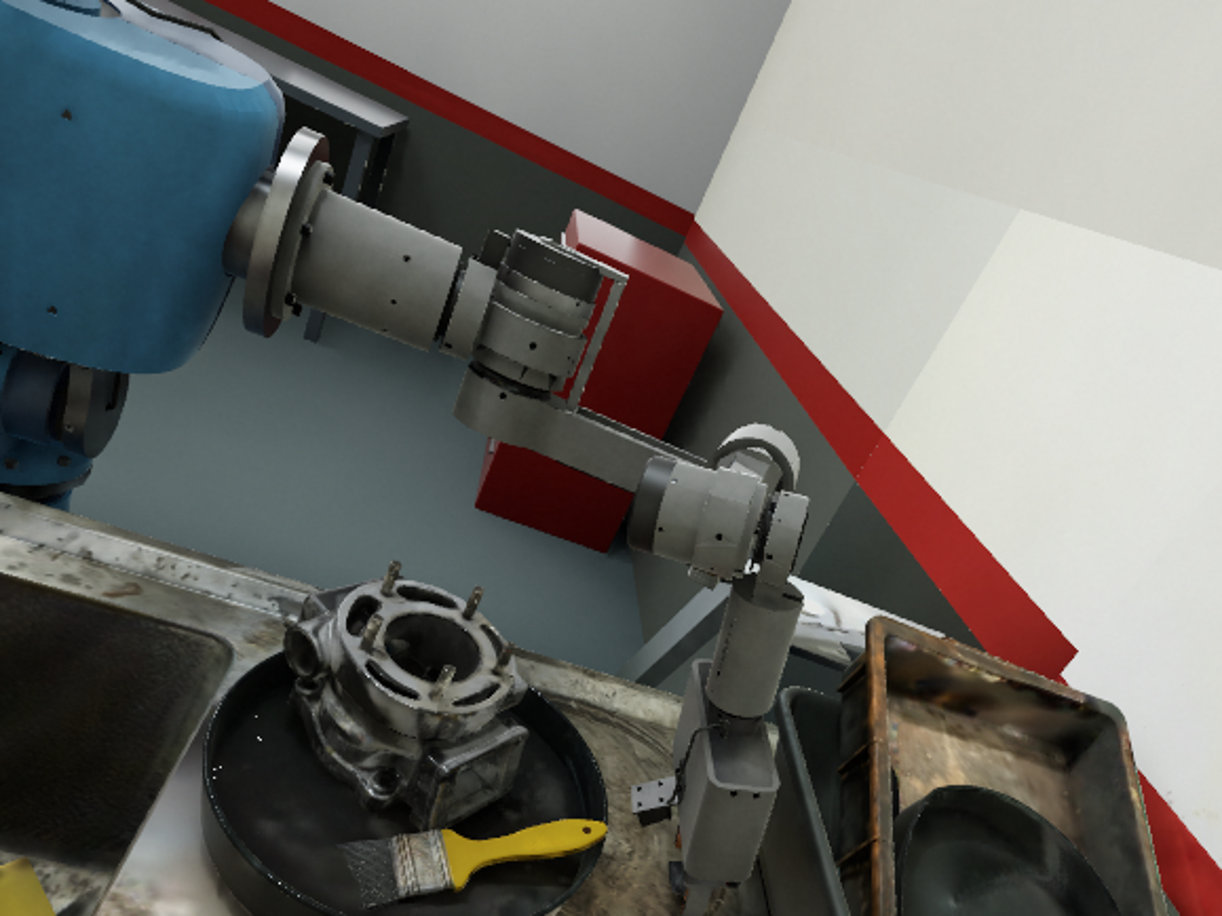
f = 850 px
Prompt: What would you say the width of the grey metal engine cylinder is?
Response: Maybe 15.3 cm.

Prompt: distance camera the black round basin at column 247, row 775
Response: That's 54.8 cm.

